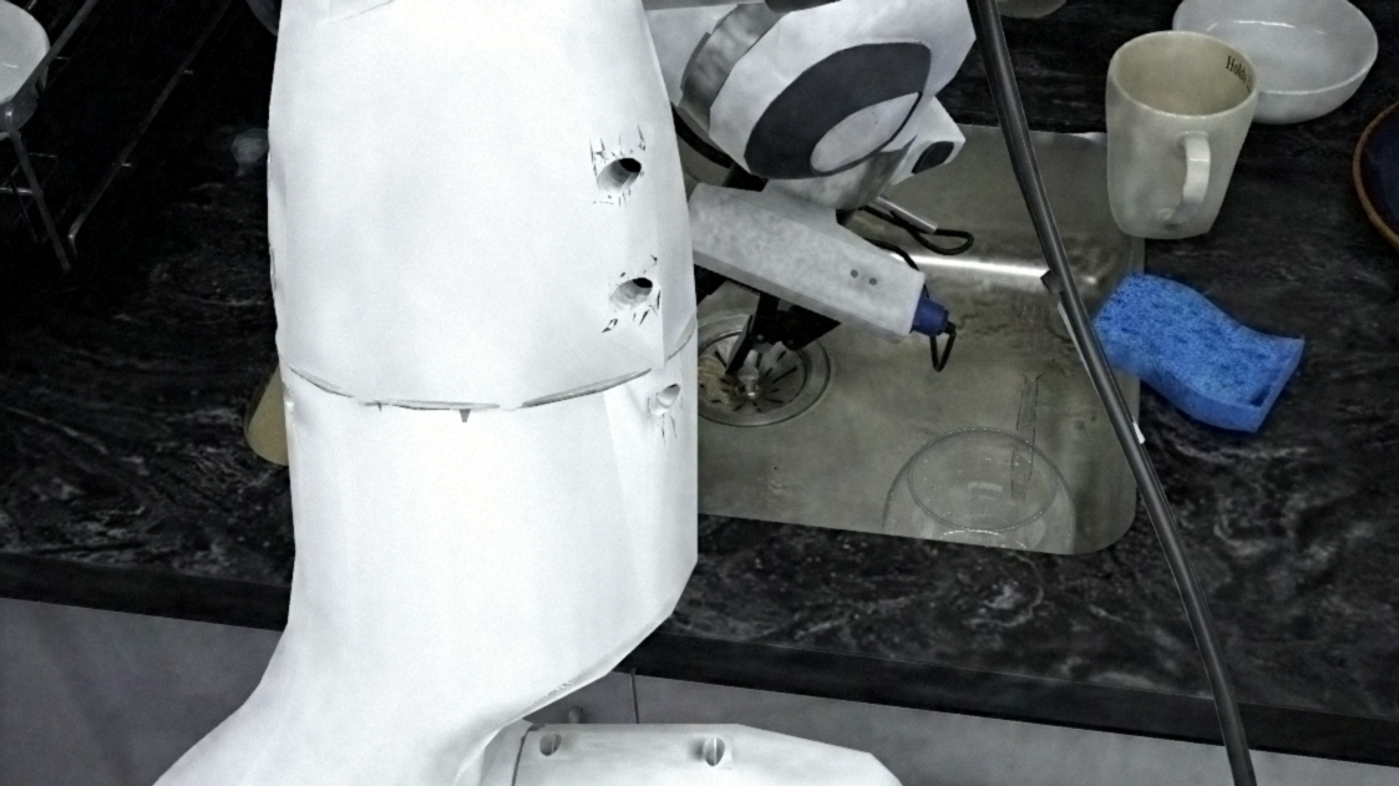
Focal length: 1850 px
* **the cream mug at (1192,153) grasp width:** 8.4 cm.
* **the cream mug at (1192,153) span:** 13.2 cm.
